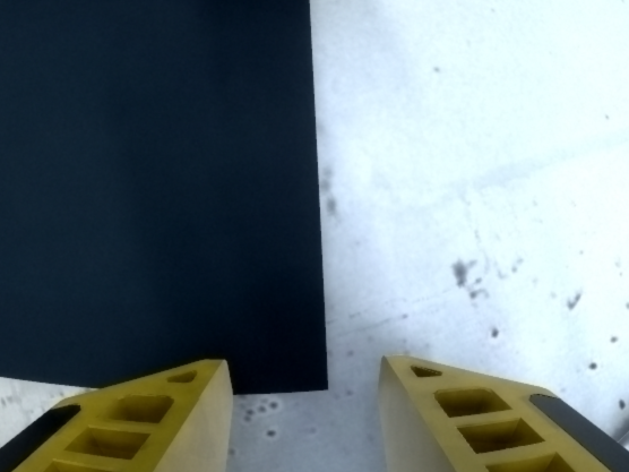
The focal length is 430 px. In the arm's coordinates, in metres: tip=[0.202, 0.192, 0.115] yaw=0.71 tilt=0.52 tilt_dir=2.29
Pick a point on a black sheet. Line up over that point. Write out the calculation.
Black sheet: pixel (118, 258)
Going straight down, the gripper lands at: (305, 348)
Error right in the picture ~ -0.060 m
Error up in the picture ~ 0.029 m
Picture right, in the arm's axes = (cos(yaw), sin(yaw)) = (cos(0.71), sin(0.71)) = (0.758, 0.652)
Picture up, in the arm's axes = (-sin(yaw), cos(yaw)) = (-0.652, 0.758)
Move = error right * picture right + error up * picture up = -0.060 * (0.758, 0.652) + 0.029 * (-0.652, 0.758) = (-0.064, -0.017) m
New position = tip + move = (0.202, 0.192) + (-0.064, -0.017) = (0.138, 0.175) m
Length of the move = sqrt((-0.064)**2 + (-0.017)**2) = 0.066 m
Lined up before moving (within 0.02 m)? 0.066 >= 0.02, so no
